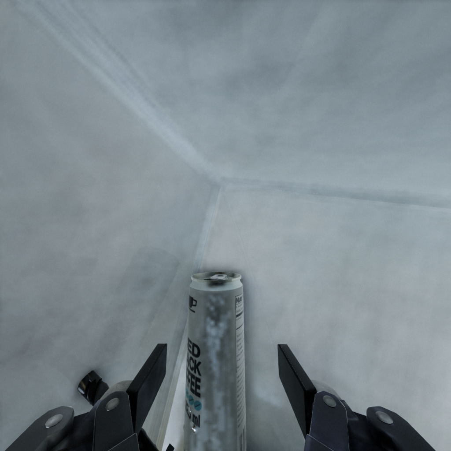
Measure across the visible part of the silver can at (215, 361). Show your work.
Real size: about 5.4 cm
Edge pixels: (186, 361), (244, 361)
Size in the image = 244 - 186 = 58 px
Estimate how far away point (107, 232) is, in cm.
9.3
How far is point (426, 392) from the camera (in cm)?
12.2
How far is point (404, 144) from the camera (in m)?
0.086
